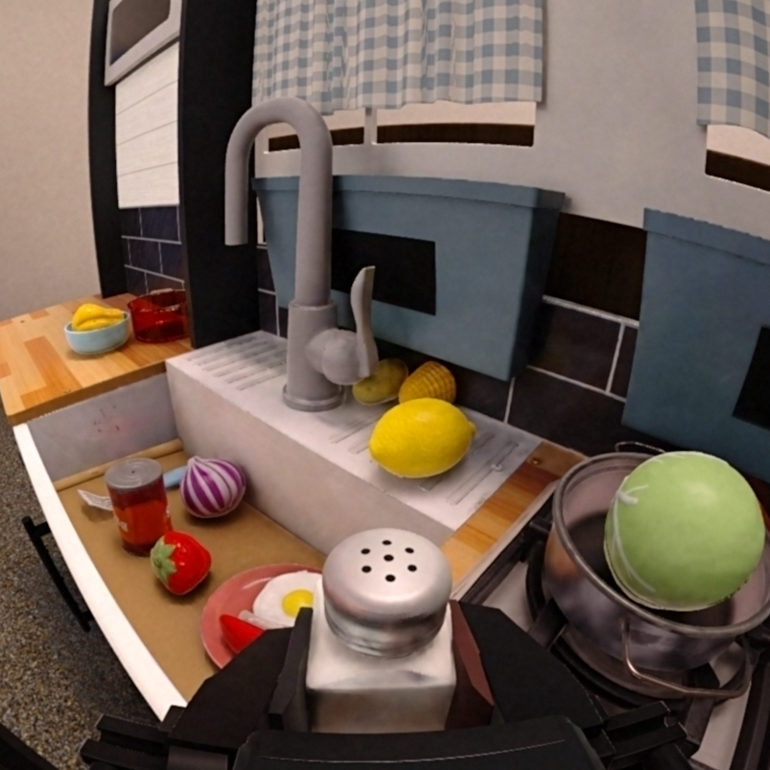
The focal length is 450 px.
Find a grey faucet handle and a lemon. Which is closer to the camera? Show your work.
Grey faucet handle: at (345, 350), depth ~ 29.0 cm
Lemon: at (414, 426), depth ~ 23.3 cm
Compare the depths: 23.3 < 29.0
Answer: lemon
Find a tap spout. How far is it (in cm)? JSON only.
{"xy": [287, 107], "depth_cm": 25.8}
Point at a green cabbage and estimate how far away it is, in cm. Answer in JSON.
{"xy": [686, 563], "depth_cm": 10.1}
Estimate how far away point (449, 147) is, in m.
0.269
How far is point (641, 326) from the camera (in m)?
0.191
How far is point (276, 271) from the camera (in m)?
0.377
